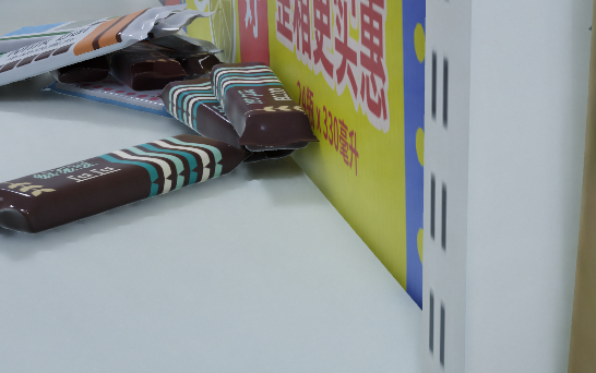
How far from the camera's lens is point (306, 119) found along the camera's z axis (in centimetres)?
59.9

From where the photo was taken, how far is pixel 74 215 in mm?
548

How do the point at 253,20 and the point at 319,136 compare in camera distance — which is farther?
the point at 253,20

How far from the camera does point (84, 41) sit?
742 mm

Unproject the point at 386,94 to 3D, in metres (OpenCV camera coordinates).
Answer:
(0.031, -0.032, 0.476)

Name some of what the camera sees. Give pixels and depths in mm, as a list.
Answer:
- dark brown candy bar (186, 156): 594 mm

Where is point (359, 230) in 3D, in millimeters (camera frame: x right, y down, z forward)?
(24, 17, 533)

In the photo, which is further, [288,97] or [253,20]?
[253,20]

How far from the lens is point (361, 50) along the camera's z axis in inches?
19.84

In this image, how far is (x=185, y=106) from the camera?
68.5 cm

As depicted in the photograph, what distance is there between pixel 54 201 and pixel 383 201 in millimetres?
134

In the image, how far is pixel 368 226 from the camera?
1.705 ft

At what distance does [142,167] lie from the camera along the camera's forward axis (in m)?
0.576

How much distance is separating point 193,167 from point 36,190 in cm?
8.1

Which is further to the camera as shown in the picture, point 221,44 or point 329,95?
point 221,44

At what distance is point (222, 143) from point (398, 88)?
0.168 meters

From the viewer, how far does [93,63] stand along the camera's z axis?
775 millimetres

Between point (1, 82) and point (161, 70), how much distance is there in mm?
89
